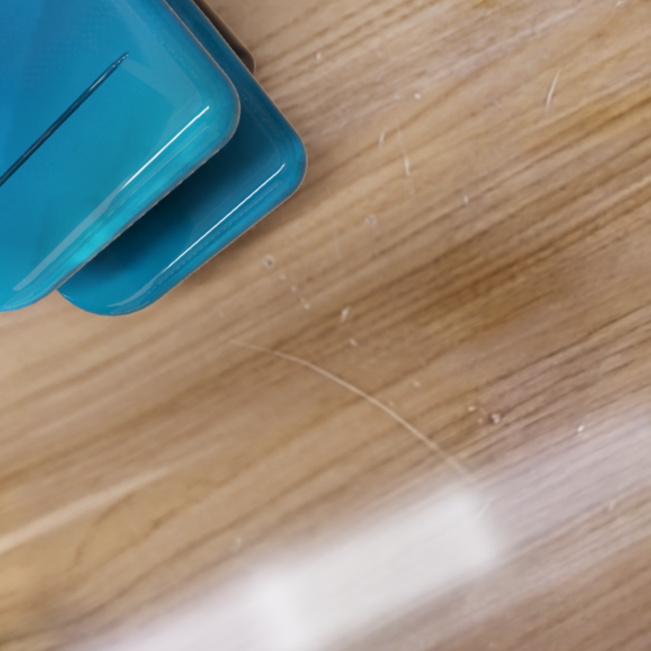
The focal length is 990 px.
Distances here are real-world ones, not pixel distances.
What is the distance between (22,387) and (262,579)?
125mm

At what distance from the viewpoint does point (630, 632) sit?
15.07 inches

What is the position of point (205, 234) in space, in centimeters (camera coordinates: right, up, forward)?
(-4.0, 3.0, 33.0)

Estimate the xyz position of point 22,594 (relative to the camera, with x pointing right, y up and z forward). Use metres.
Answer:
(-0.120, -0.107, 0.398)

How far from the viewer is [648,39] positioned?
40.9 centimetres

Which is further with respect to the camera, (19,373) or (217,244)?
(19,373)

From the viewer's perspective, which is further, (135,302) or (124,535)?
(124,535)

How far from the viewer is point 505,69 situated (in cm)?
41.1

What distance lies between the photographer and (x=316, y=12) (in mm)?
418

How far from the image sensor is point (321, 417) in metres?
0.399

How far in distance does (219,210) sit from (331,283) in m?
0.087

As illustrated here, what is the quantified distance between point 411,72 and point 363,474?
0.552 feet

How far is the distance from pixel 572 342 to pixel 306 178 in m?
0.128

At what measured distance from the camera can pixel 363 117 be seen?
0.412 m

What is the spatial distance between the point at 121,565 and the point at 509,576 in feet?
0.503

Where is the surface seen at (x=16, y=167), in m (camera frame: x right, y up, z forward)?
(-0.081, 0.042, 0.261)

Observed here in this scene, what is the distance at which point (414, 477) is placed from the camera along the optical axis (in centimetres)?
39.4

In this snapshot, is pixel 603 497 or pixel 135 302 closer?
pixel 135 302

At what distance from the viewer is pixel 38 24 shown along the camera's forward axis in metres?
0.259

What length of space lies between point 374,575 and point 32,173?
21.3cm

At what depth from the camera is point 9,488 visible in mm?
403
